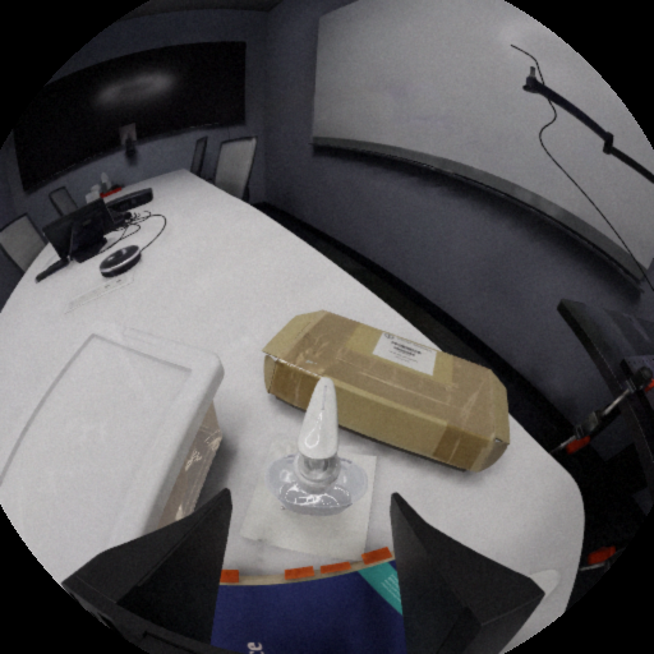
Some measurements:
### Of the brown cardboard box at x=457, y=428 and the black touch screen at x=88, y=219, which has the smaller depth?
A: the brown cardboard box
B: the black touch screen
A

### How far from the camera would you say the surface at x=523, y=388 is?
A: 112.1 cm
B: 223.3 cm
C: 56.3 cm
A

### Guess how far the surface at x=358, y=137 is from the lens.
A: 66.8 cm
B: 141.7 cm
B

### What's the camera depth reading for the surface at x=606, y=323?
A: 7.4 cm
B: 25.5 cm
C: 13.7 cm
B

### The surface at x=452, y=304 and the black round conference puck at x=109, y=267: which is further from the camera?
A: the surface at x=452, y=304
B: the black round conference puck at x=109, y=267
A

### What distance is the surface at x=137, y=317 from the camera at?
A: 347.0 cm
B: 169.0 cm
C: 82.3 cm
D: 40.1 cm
D

